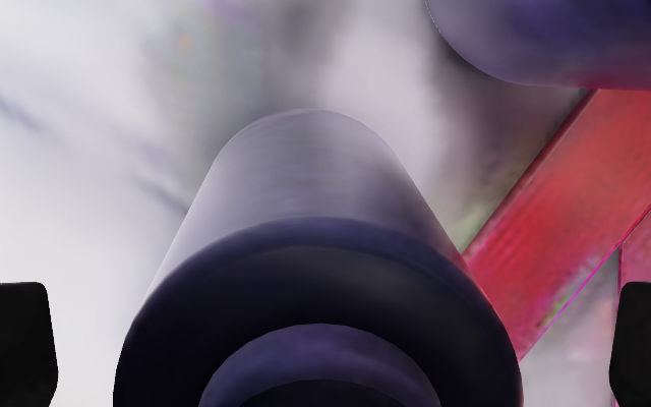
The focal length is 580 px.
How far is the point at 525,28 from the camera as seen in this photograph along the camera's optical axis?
0.085 m

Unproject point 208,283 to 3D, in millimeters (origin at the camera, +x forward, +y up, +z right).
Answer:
(58, -8, -12)

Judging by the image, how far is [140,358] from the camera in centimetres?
6.0

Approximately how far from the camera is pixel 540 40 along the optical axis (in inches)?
3.29

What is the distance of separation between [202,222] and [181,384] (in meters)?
0.020

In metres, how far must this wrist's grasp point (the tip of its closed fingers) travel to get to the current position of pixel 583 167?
0.094

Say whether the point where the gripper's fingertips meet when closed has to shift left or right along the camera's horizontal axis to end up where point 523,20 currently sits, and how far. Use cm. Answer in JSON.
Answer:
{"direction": "right", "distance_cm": 2.7}

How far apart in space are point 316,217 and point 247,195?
0.61 inches

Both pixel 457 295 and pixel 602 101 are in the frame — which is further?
pixel 602 101

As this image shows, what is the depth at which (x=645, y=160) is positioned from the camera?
0.140m

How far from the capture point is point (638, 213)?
0.470 feet

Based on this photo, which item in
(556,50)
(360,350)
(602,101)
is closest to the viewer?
(360,350)

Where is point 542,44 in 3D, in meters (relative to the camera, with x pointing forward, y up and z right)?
(0.084, 0.023, 0.032)

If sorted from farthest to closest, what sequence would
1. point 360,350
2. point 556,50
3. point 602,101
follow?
point 602,101 > point 556,50 > point 360,350

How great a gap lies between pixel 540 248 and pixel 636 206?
0.99 inches

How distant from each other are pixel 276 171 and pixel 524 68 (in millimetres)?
53

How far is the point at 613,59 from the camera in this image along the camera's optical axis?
0.071 metres

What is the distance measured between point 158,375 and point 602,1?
0.199ft

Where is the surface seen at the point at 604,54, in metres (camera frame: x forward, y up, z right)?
(0.071, 0.018, 0.034)

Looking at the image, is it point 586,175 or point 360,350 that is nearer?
point 360,350

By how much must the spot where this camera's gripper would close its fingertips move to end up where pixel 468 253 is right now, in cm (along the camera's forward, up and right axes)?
(7.3, 0.3, 3.5)

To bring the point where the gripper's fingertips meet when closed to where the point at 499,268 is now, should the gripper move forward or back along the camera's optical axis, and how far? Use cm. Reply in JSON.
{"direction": "forward", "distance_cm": 7.4}

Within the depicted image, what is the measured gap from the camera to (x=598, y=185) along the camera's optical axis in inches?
5.57

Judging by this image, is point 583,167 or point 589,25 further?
point 583,167

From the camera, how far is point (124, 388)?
0.062 meters

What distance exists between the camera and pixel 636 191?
0.466ft

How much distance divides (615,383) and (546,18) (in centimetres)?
4.7
